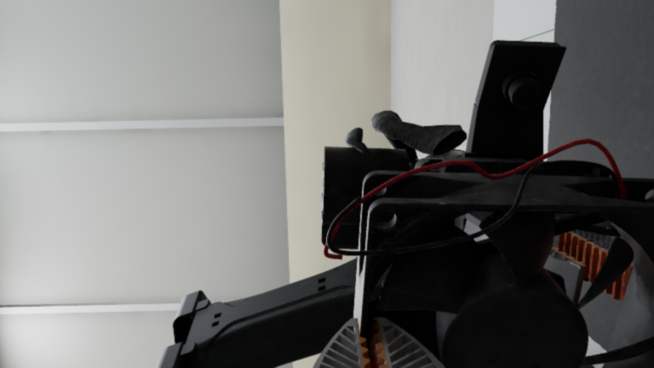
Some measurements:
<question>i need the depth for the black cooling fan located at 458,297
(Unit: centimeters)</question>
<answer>13.6 cm.</answer>
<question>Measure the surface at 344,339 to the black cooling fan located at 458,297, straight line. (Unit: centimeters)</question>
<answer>3.5 cm.</answer>
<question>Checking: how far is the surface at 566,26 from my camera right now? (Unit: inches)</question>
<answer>22.5 in.</answer>
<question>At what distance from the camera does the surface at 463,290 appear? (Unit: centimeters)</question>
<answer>13.7 cm.</answer>
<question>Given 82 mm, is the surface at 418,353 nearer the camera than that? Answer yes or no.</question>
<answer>No.</answer>
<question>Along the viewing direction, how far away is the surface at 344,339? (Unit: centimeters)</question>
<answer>13.3 cm.</answer>
